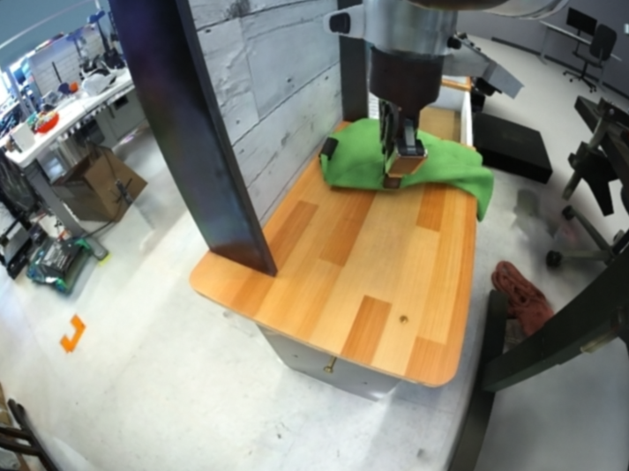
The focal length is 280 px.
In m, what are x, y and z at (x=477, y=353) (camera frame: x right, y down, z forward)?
(0.498, 0.363, 0.720)

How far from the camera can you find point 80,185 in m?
1.141

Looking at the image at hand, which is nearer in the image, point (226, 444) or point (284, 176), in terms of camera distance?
point (284, 176)

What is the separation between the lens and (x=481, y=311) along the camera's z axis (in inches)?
31.65

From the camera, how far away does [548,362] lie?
1.249 feet

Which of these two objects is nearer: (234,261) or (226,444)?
(234,261)

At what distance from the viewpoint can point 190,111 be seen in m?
0.160

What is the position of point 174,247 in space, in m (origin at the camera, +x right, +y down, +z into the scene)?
(-0.581, 0.052, 1.079)

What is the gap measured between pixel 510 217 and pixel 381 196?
3.392 feet

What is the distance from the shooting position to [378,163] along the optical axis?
1.228ft

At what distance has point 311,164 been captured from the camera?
41.1cm

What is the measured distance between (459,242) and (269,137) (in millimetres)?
248

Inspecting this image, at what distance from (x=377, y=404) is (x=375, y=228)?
0.592 m

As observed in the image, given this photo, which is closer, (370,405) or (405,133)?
(405,133)

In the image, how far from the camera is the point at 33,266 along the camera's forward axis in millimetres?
1010

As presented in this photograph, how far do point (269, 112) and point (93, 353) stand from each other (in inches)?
43.06

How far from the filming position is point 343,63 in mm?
405
